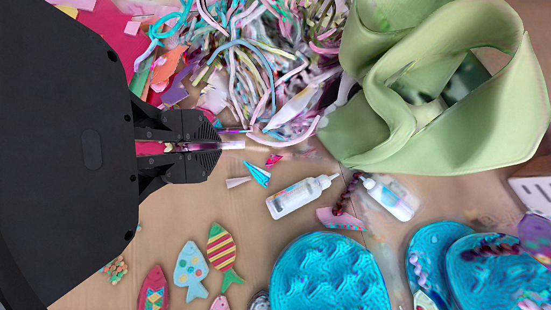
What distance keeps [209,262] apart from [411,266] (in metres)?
0.279

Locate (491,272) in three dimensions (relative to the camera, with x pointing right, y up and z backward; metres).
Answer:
(0.275, -0.149, -0.214)

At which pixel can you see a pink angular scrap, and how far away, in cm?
(345,219), 24.6 cm

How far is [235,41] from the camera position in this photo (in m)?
0.251

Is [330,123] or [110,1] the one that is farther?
[110,1]

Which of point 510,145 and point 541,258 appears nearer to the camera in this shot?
point 510,145

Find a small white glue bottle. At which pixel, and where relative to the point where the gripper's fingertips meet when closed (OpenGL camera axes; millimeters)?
(390, 199), offset (241, -74, -35)

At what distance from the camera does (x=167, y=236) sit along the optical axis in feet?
0.739

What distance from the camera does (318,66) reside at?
266 millimetres

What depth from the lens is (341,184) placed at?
26.3 centimetres

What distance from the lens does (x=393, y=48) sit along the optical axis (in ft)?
0.454

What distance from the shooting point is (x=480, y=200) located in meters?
0.274

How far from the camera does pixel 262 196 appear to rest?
24.8 cm

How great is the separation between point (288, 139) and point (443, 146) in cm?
18.1

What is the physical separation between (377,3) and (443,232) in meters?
0.328

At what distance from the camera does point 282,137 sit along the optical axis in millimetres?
262

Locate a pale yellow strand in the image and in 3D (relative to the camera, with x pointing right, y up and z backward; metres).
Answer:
(261, 44), at (-0.021, 0.168, -0.257)

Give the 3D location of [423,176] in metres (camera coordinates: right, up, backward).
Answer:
(0.244, -0.035, -0.277)

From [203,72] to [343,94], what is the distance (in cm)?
21.2

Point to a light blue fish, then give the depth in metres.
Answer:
(195, 263), 0.217 metres

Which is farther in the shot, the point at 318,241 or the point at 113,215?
the point at 318,241
